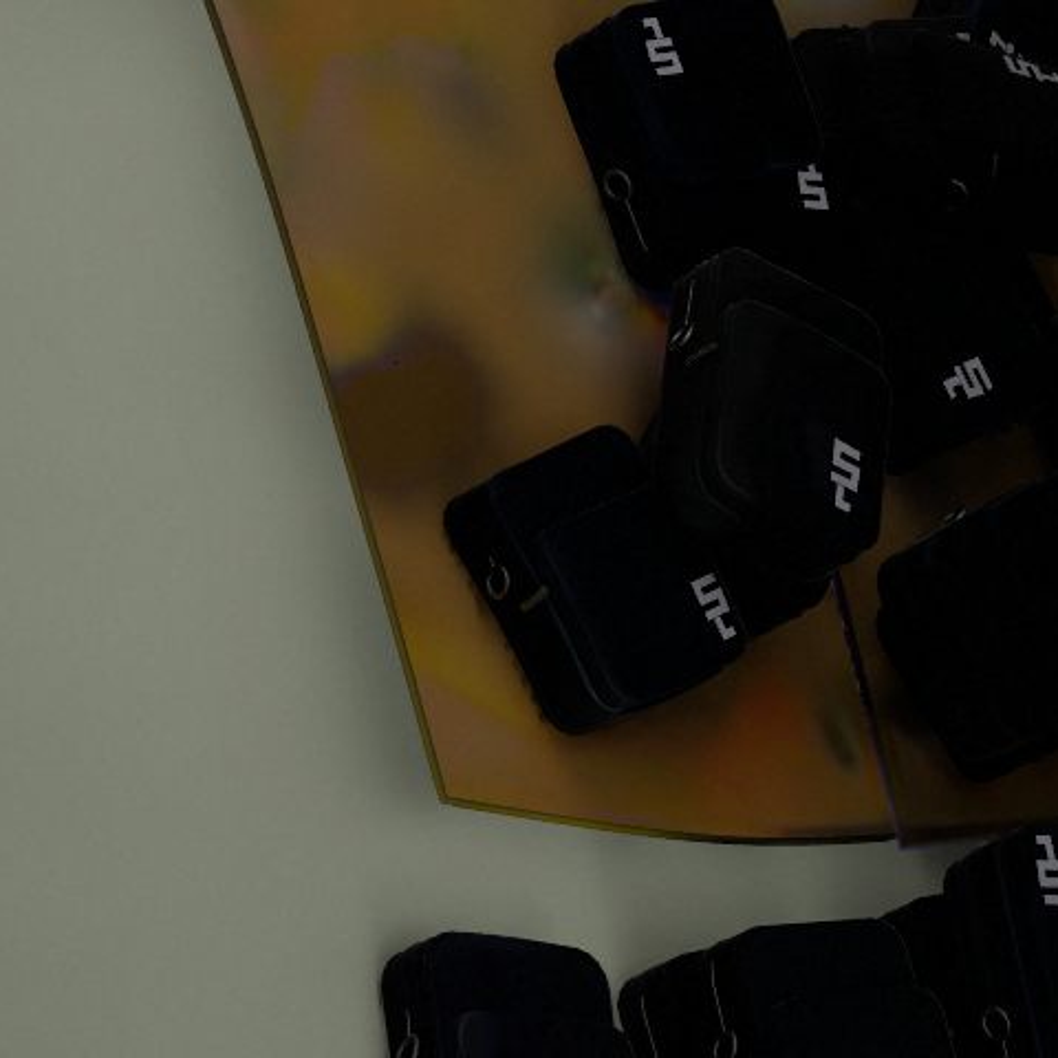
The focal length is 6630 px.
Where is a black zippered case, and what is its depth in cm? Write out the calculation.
Pixel: (772, 477)
Edge pixels: (757, 572), (790, 273)
Size in pixels = √((790 - 757)² + (572 - 273)²) = 301 px
True size ≈ 19.0 cm
Depth = focal length · true size / size in pixels = 6630 · 19.0 / 301 = 418.5 cm
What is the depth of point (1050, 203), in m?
4.151
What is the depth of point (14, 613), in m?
3.704
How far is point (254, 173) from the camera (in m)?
3.931
